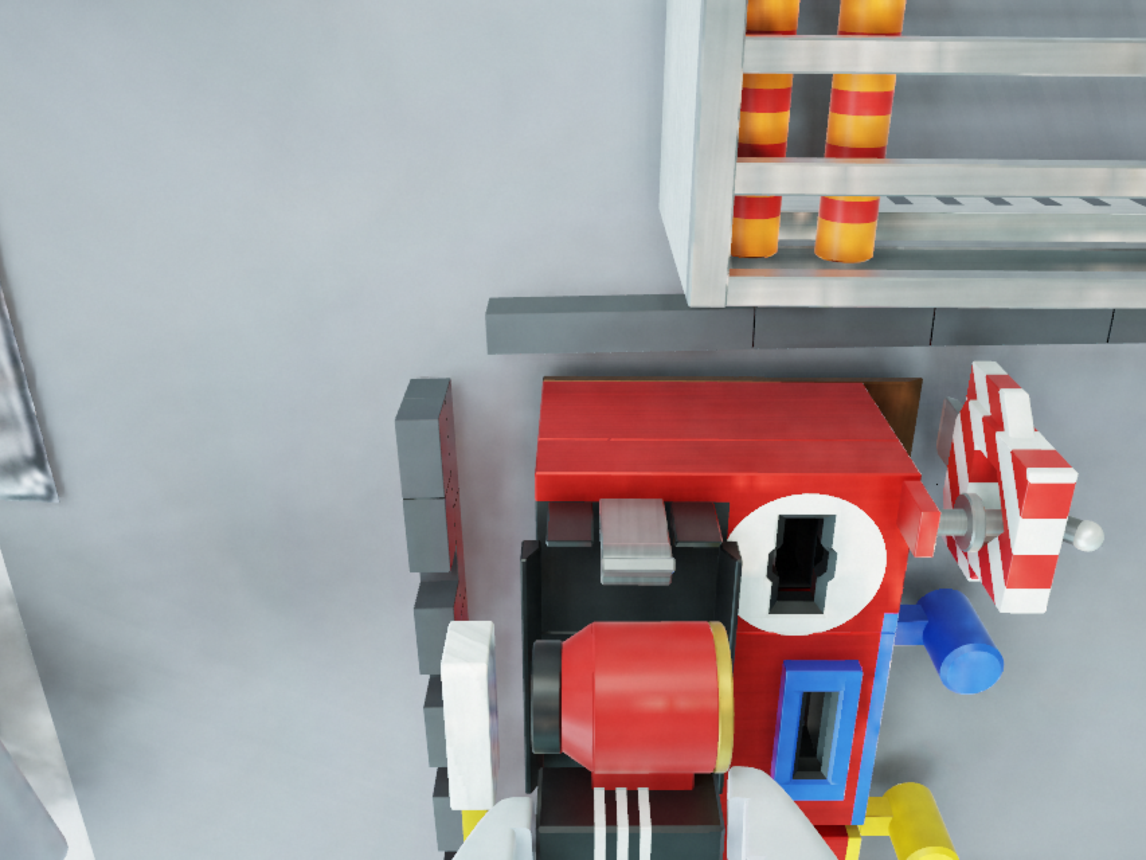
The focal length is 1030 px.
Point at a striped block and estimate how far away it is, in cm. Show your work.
Position in the image: (994, 461)
Opposite edges: (1006, 373), (1006, 612)
Span in the image = 612 - 373 = 239 px
True span ≈ 3.7 cm
Depth = focal length · true span / span in the image = 1030 · 3.7 / 239 = 15.9 cm
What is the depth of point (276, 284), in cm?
19.0
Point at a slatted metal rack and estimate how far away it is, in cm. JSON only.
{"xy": [949, 254], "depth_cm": 14.6}
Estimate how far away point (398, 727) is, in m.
0.235
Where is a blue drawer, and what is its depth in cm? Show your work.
Position in the image: (959, 637)
Opposite edges: (918, 600), (973, 693)
Span in the image = √((973 - 918)² + (693 - 600)²) = 108 px
True span ≈ 2.1 cm
Depth = focal length · true span / span in the image = 1030 · 2.1 / 108 = 20.0 cm
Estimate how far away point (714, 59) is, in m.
0.120
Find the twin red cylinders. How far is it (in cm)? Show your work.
Position in the image: (601, 707)
Opposite edges: (532, 741), (733, 741)
Span in the image = 733 - 532 = 201 px
True span ≈ 2.6 cm
Depth = focal length · true span / span in the image = 1030 · 2.6 / 201 = 13.3 cm
